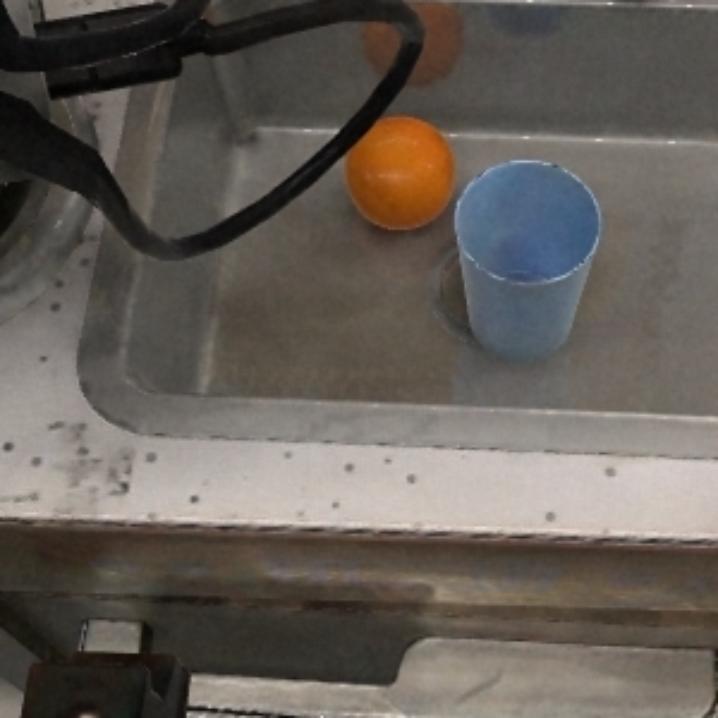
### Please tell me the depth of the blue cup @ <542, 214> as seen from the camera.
45.4 centimeters

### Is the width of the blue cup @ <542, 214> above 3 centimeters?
Yes

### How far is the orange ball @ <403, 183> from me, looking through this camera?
46.5 centimeters

